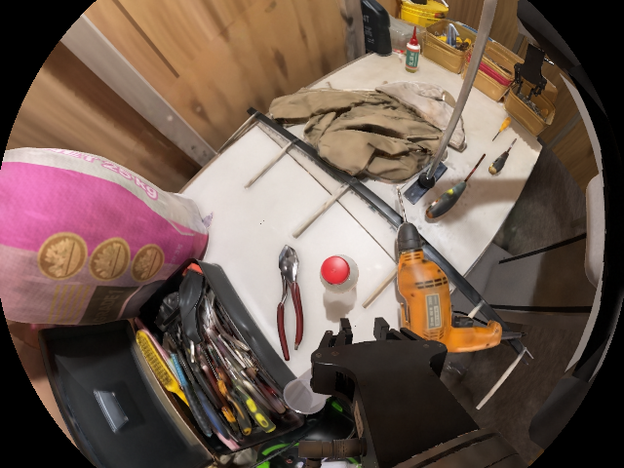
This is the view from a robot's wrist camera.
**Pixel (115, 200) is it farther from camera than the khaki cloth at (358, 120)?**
nope

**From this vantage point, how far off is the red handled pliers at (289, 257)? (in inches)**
15.8 in

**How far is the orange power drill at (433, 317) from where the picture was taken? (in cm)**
27.8 cm

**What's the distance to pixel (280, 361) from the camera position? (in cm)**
35.2 cm

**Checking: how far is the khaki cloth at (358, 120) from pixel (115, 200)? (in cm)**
43.8 cm

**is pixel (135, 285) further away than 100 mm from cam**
yep

